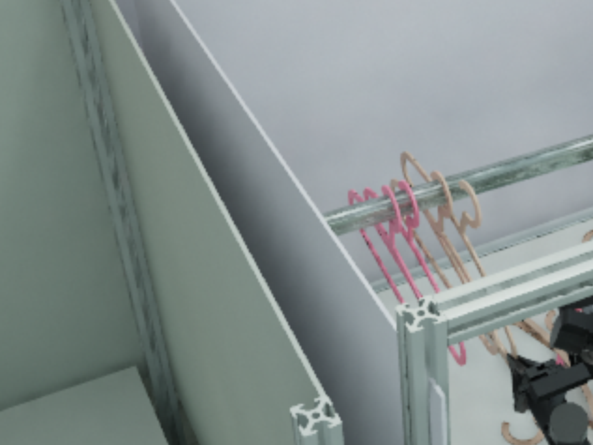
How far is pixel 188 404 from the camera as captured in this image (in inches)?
107.11

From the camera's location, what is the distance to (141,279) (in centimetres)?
266.8

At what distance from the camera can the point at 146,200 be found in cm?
236.3

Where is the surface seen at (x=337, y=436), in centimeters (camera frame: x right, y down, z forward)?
(4.0, 20.8, 143.1)

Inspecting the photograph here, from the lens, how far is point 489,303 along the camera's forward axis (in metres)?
1.459

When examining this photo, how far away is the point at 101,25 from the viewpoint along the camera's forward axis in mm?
2223

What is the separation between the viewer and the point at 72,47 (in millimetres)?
2338

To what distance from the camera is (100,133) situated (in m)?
2.426

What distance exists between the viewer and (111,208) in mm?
2531

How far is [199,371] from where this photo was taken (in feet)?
7.866
